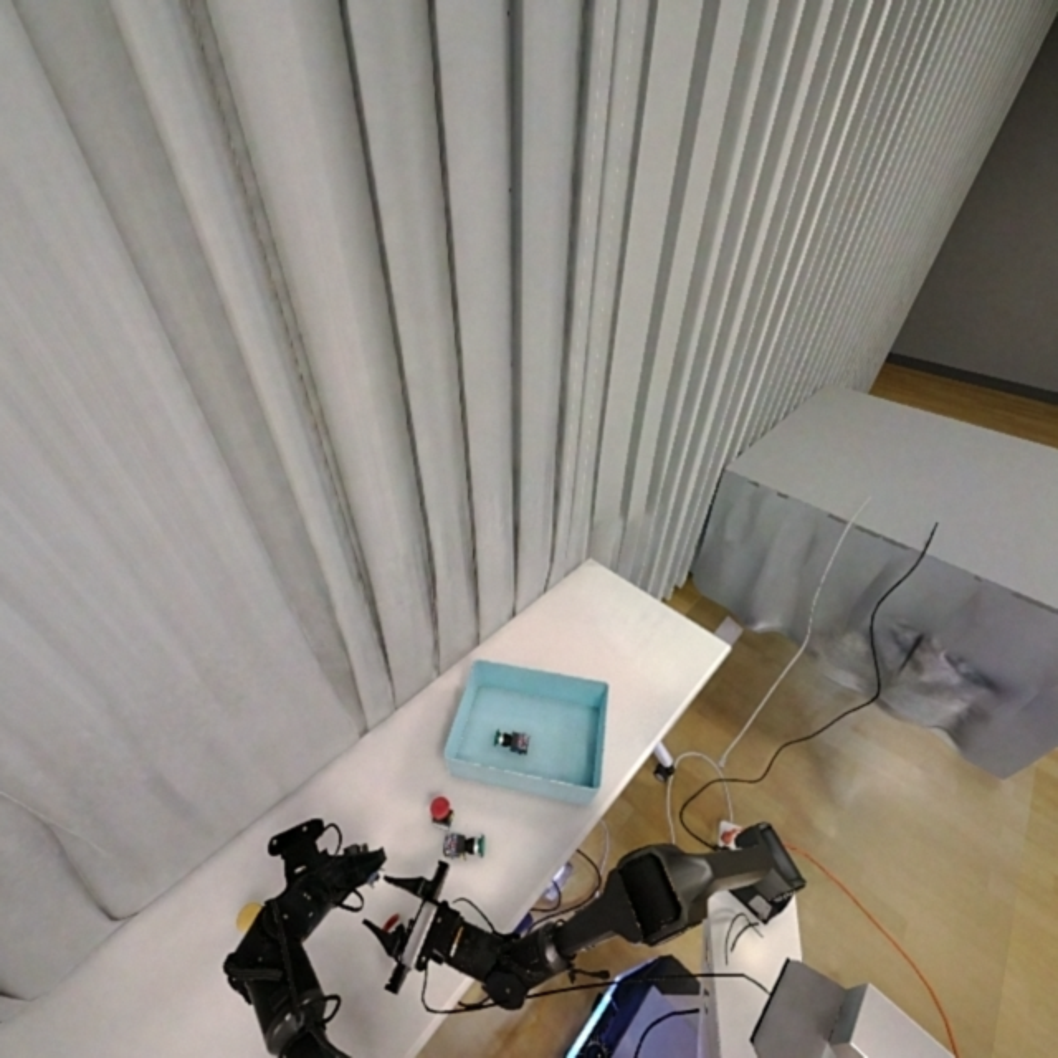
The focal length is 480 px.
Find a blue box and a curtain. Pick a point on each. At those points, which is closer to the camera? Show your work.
Blue box: pixel (548, 767), depth ≈ 104.8 cm
Curtain: pixel (571, 55), depth ≈ 67.6 cm
Depths: 67.6 < 104.8
Answer: curtain
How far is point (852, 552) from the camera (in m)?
1.780
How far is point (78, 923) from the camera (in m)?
0.748
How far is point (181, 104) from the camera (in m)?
0.408
